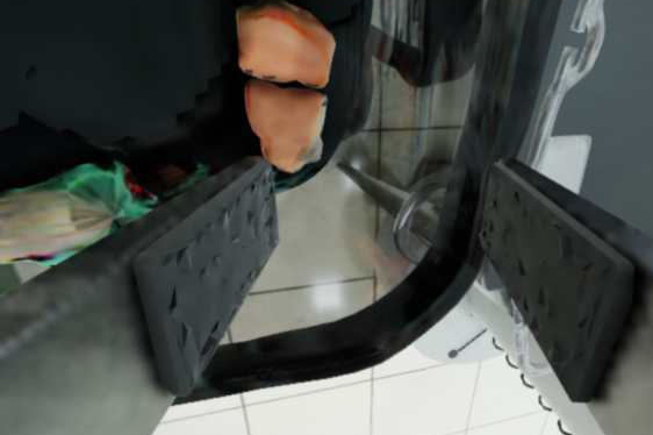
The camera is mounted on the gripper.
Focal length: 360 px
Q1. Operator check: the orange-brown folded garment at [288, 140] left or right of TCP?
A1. Left.

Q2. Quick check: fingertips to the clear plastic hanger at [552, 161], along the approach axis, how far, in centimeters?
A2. 18.6 cm.

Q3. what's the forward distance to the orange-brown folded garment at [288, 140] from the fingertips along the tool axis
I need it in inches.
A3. 8.5 in.

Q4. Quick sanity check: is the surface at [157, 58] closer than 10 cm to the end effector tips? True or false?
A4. False.

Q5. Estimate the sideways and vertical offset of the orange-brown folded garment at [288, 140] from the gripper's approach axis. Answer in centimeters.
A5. Left 7.6 cm and down 2.2 cm.

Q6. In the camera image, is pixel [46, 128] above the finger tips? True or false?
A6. True.

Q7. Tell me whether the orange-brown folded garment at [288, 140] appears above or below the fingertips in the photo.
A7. Above.

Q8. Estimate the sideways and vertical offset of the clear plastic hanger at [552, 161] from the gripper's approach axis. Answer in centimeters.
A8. Right 13.1 cm and down 3.2 cm.

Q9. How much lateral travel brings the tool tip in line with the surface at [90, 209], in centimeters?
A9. Left 20.4 cm.

